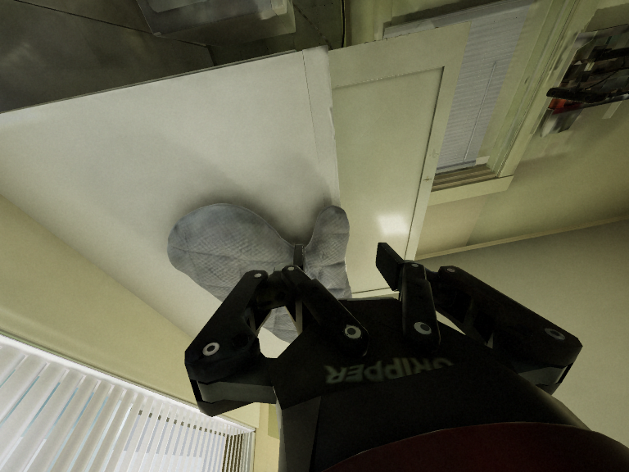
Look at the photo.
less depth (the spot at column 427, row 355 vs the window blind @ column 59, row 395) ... The spot at column 427, row 355.
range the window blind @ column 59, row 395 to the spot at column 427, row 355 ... 35.3cm.
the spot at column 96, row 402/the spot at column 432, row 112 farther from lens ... The spot at column 432, row 112.
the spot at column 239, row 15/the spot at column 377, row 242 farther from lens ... The spot at column 377, row 242.
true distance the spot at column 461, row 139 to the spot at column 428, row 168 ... 89.0cm.
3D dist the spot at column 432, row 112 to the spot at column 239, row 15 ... 51.6cm.
